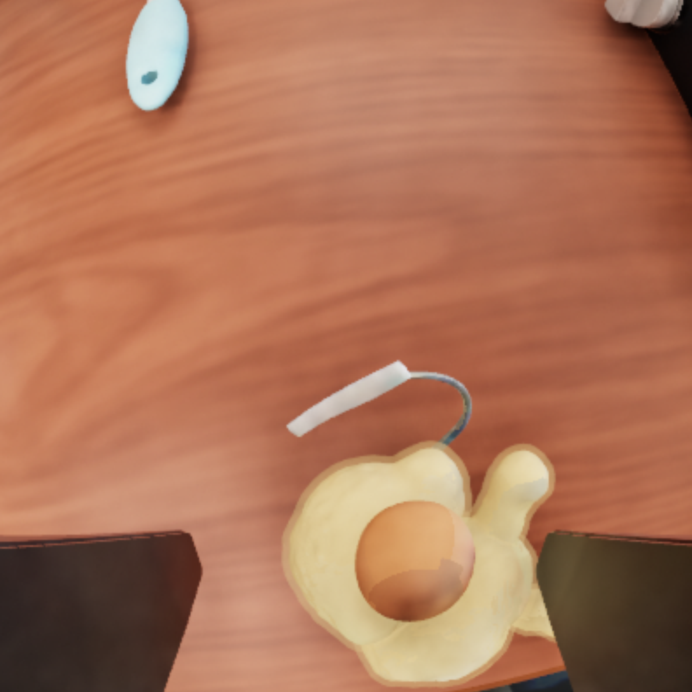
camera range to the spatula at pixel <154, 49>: 12.4 centimeters.
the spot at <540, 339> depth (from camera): 11.7 centimeters.
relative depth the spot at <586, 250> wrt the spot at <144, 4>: -2.0 centimeters.
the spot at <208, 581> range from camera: 11.5 centimeters.
